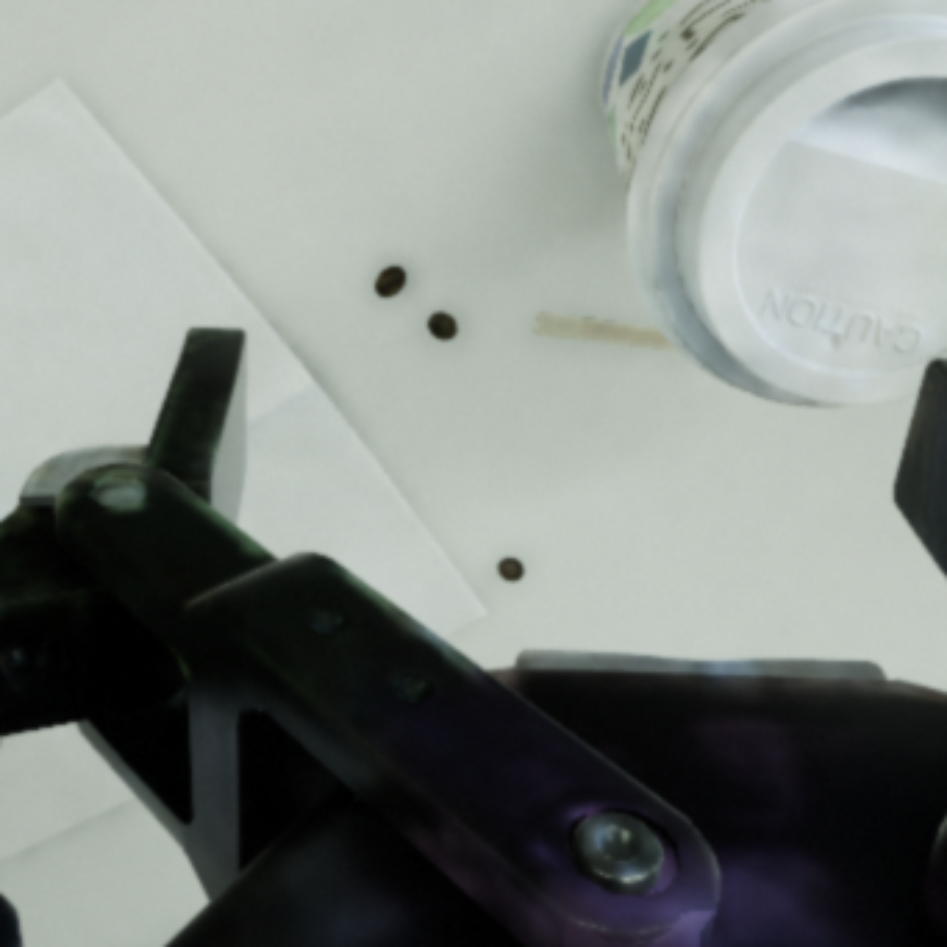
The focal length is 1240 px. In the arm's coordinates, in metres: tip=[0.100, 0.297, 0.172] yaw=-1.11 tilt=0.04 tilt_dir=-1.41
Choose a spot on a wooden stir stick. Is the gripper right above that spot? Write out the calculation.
Wooden stir stick: pixel (601, 326)
Spot straight below the gripper: (442, 42)
Offset right in the picture ≈ 0.056 m
Offset up in the picture ≈ -0.085 m
Picture right, in the arm's axes = (cos(yaw), sin(yaw)) = (cos(-1.11), sin(-1.11)) = (0.445, -0.896)
Picture up, in the arm's axes = (-sin(yaw), cos(yaw)) = (0.896, 0.445)
Move = offset right × picture right + offset up × picture up = 0.056 × (0.445, -0.896) + (-0.085) × (0.896, 0.445) = (-0.051, -0.088) m
Goal = tip + move = (0.100, 0.297) + (-0.051, -0.088) = (0.049, 0.209) m
Length of the move = √((-0.051)² + (-0.088)²) = 0.102 m
Lined up (within 0.02 m)? 0.102 ≥ 0.02, so no
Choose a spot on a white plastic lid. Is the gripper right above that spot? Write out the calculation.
White plastic lid: pixel (828, 245)
Spot straight below the gripper: (442, 42)
Offset right in the picture ≈ 0.064 m
Offset up in the picture ≈ -0.007 m
Picture right, in the arm's axes = (cos(yaw), sin(yaw)) = (cos(-1.11), sin(-1.11)) = (0.445, -0.896)
Picture up, in the arm's axes = (-sin(yaw), cos(yaw)) = (0.896, 0.445)
Move = offset right × picture right + offset up × picture up = 0.064 × (0.445, -0.896) + (-0.007) × (0.896, 0.445) = (0.022, -0.060) m
Goal = tip + move = (0.100, 0.297) + (0.022, -0.060) = (0.122, 0.237) m
Length of the move = √(0.022² + (-0.060)²) = 0.064 m
Lined up (within 0.02 m)? 0.064 ≥ 0.02, so no
